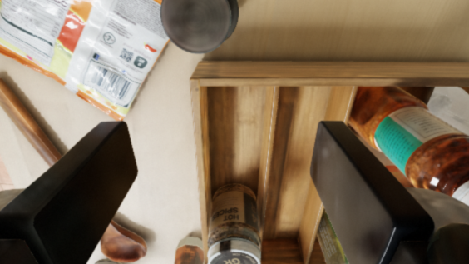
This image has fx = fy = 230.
Q1. What's the approach distance from the fingertips to the brown wooden utensil located at column 45, row 145?
(A) 15cm
(B) 7cm
A1. (A)

Q2. What's the approach distance from the fingertips to the spot at column 27, row 161?
(A) 31cm
(B) 16cm
A2. (B)

Q3. What's the approach distance from the fingertips to the spot at column 172, row 211?
(A) 7cm
(B) 16cm
(C) 11cm
A3. (B)

Q4. Sideways move to line up with the brown wooden utensil located at column 45, row 145, please.
(A) right 21cm
(B) left 21cm
A4. (B)

Q5. What's the sideways correction so the jaws line up with the spot at column 27, row 161?
(A) left 25cm
(B) right 25cm
A5. (A)

Q6. By how much, and which way, is the spot at column 172, row 211 off to the side of the gripper?
(A) right 8cm
(B) left 8cm
A6. (B)

